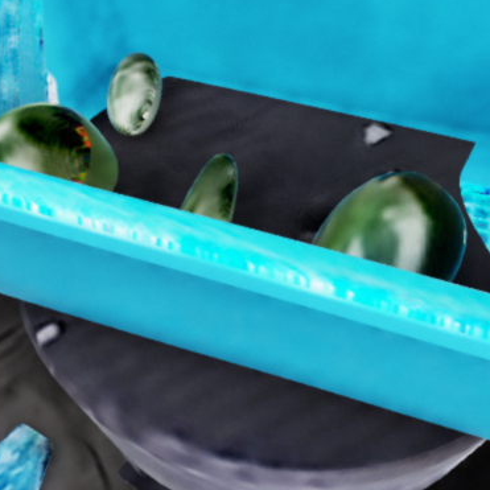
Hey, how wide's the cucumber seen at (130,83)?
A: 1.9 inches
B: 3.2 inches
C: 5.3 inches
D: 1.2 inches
D
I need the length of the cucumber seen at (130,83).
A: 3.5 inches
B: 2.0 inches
B
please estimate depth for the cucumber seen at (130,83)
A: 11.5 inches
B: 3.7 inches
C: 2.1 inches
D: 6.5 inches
A
